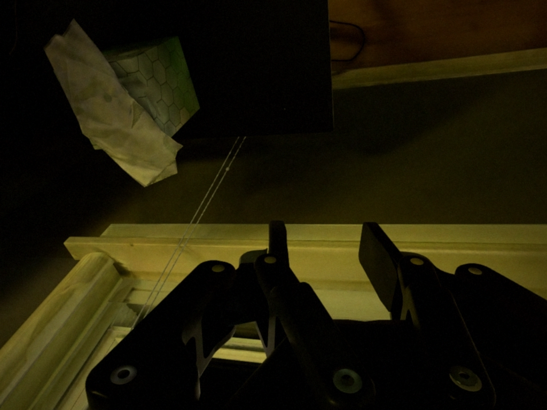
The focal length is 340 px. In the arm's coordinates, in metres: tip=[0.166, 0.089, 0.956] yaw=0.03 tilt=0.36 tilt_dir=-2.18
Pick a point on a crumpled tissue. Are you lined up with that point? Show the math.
Crumpled tissue: at (80, 77)
Going straight down, the gripper lands at: (354, 0)
Offset right in the picture ≈ -0.306 m
Offset up in the picture ≈ -0.016 m
Picture right, in the arm's axes = (cos(yaw), sin(yaw)) = (cos(0.03), sin(0.03)) = (1.000, 0.030)
Picture up, in the arm's axes = (-sin(yaw), cos(yaw)) = (-0.030, 1.000)
Move = offset right * picture right + offset up * picture up = -0.306 * (1.000, 0.030) + (-0.016) * (-0.030, 1.000) = (-0.306, -0.025) m
Target = tip + move = (0.166, 0.089) + (-0.306, -0.025) = (-0.140, 0.064) m
Distance to move = sqrt((-0.306)^2 + (-0.025)^2) = 0.307 m
Lined up (within 0.02 m)? 0.307 >= 0.02, so no
